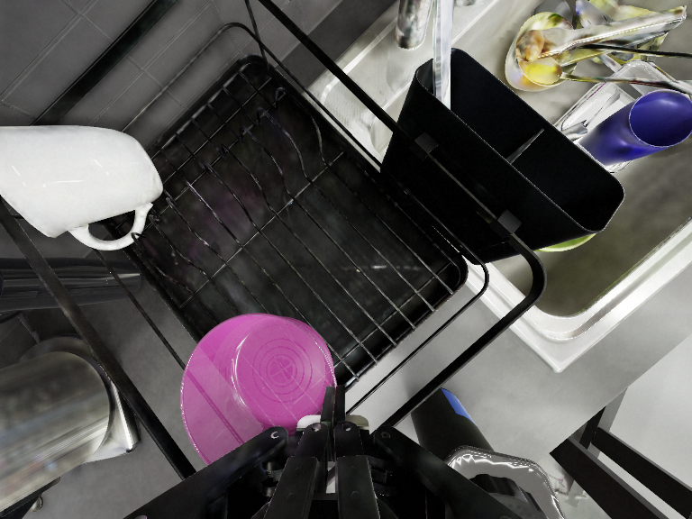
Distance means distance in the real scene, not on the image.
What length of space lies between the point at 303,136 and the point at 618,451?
158.0 centimetres

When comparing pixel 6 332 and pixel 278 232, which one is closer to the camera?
pixel 278 232

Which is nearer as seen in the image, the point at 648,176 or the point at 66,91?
the point at 66,91

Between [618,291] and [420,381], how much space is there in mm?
258

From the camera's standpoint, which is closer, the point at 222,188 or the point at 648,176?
the point at 222,188

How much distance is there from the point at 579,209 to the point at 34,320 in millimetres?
680

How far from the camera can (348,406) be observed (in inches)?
10.86

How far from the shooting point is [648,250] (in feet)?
0.848

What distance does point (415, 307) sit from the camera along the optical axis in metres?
0.249

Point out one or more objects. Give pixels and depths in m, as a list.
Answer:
- silvery utensil [442,6]: 0.129 m
- white mug [82,175]: 0.181 m
- dark blue container [645,120]: 0.319 m
- black dish rack [245,228]: 0.276 m

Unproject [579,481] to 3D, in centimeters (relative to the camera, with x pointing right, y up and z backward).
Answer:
(66.0, -62.7, -60.0)

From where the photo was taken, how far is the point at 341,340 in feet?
0.842

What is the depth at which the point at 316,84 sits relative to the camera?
294mm

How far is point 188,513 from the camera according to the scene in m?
0.067

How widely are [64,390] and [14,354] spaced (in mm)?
185

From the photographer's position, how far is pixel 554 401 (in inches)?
10.01

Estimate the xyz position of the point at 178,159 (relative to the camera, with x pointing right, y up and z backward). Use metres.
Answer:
(-0.225, 0.134, -0.286)

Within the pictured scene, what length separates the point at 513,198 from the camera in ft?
0.462
